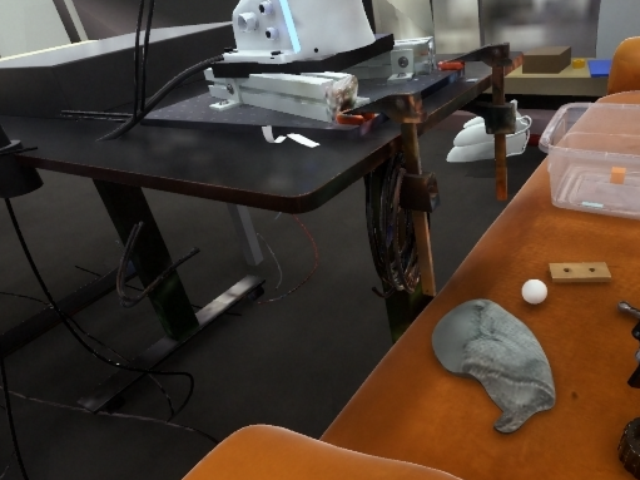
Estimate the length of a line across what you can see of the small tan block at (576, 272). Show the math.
Real size ≈ 8.8 cm
Endpoints: (549, 273), (608, 271)
Size in pixels = √((608 − 549)² + (273 − 271)²) = 59 px
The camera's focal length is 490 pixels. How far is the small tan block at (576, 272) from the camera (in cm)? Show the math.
Distance from the camera = focal length × real size / size in pixels = 490 × 8.8 / 59 = 73.1 cm
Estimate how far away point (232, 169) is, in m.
0.51
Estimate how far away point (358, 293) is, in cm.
157.6
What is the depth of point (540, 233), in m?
0.90
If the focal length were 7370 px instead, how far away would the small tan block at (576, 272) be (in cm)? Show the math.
Distance from the camera = focal length × real size / size in pixels = 7370 × 8.8 / 59 = 1099.3 cm
